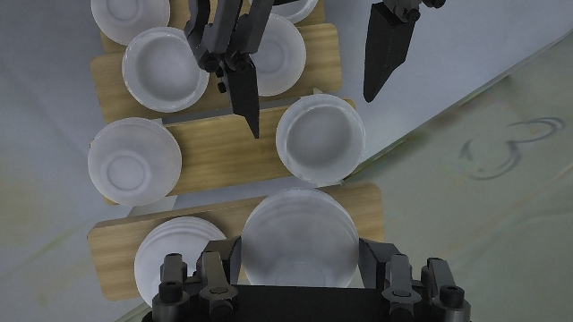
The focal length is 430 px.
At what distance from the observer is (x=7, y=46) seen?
1.358ft

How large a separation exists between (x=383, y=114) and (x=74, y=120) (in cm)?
32.4

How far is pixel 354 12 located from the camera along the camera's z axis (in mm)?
441

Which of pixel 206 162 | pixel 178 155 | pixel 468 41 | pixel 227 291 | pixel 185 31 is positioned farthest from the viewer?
pixel 468 41

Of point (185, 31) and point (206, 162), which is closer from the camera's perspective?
point (185, 31)

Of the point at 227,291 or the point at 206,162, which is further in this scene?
the point at 206,162

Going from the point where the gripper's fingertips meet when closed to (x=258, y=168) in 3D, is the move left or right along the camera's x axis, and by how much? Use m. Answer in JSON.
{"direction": "left", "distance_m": 0.028}

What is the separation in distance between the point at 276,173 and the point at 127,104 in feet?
0.436

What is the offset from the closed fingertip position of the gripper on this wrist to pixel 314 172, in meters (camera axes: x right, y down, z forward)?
(0.013, -0.036, 0.069)

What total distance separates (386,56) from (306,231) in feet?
0.323

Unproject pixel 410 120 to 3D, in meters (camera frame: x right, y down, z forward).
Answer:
(0.137, -0.045, 0.478)

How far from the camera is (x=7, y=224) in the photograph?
0.459 metres

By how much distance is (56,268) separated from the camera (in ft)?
1.569

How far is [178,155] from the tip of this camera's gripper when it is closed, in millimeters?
111

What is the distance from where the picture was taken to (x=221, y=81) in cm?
21.2

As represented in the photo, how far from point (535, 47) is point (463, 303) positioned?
0.452 metres

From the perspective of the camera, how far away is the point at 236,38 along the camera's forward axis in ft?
0.580

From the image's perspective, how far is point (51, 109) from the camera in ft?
1.422

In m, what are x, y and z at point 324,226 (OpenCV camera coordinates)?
(0.017, 0.030, 0.198)

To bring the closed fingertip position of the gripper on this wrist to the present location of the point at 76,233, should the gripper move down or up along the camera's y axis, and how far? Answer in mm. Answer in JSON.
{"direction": "down", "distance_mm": 36}

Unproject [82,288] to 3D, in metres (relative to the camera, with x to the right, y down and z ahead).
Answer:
(-0.230, 0.144, 0.488)

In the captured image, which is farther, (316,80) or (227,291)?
(316,80)

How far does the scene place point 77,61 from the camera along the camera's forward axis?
16.70 inches

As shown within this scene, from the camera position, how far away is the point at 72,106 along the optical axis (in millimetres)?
435

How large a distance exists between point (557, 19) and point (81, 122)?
0.515 meters

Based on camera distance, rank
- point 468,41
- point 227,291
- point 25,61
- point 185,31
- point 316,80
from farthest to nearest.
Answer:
1. point 468,41
2. point 25,61
3. point 316,80
4. point 185,31
5. point 227,291

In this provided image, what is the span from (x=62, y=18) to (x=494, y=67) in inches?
17.65
